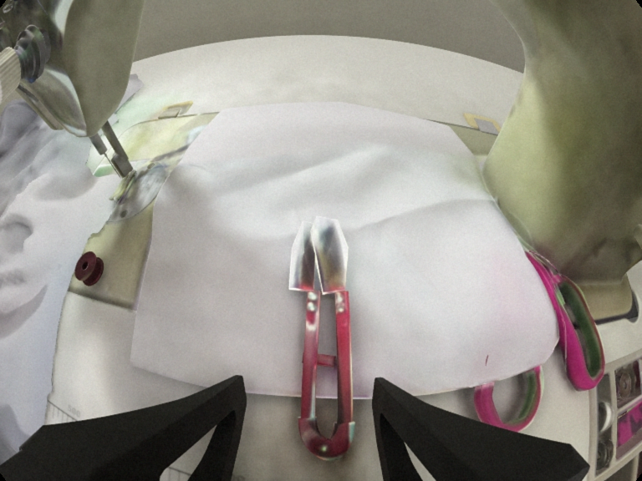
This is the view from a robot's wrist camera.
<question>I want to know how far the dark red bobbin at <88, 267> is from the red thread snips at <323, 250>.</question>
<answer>14.4 centimeters</answer>
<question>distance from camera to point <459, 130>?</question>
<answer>20.4 centimeters</answer>
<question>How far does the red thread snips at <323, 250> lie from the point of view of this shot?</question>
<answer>12.7 centimeters</answer>
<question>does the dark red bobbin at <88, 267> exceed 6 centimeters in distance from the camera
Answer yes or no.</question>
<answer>yes</answer>
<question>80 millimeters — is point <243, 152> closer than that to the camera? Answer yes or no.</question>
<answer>no</answer>
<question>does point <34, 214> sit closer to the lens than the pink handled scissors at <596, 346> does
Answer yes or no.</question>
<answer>no</answer>
